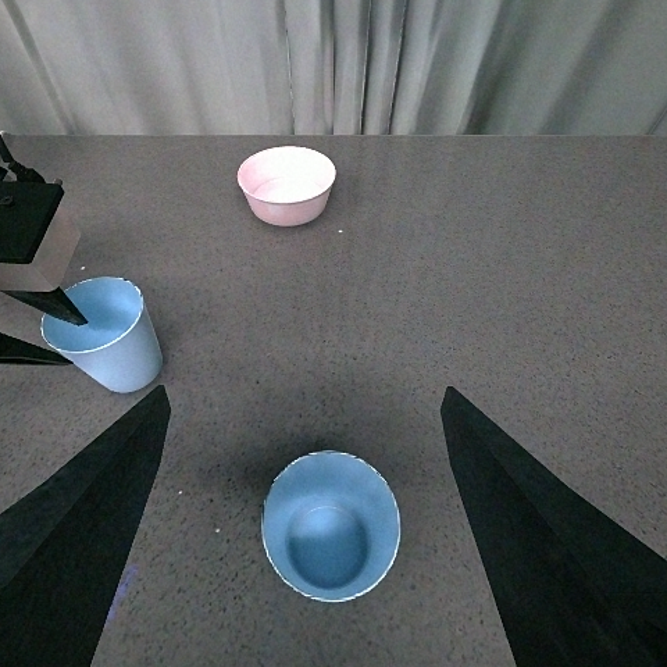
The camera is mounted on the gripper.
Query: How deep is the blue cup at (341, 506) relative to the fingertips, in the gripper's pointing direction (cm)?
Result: 8.2 cm.
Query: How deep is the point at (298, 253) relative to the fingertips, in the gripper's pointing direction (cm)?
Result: 36.0 cm.
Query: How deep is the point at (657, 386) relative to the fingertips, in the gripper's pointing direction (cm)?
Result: 18.1 cm.
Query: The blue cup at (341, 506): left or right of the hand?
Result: Right.
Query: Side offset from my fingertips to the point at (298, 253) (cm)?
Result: 1.2 cm to the left.
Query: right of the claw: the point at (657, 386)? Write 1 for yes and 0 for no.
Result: 1
